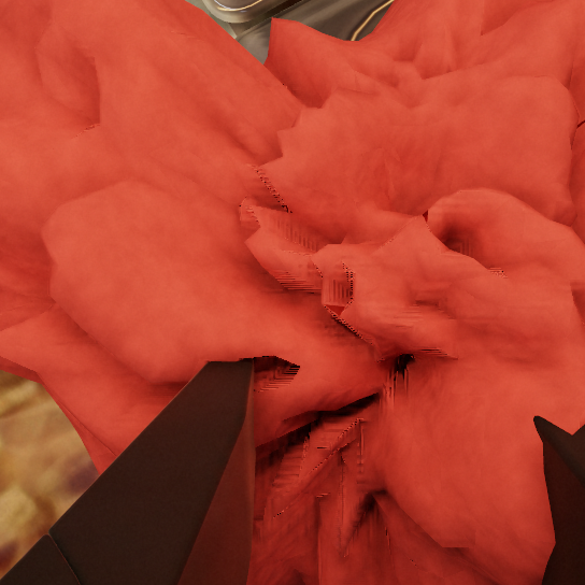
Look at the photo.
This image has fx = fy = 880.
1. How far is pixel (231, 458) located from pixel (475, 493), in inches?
Estimated: 0.9in.
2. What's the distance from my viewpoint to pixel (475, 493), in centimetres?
I'd estimate 8.1cm.
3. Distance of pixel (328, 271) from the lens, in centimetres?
That's 9.0cm.
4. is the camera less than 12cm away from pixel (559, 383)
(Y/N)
Y
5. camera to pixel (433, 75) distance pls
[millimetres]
104mm, roughly.
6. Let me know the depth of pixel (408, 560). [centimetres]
Estimated at 9.4cm.
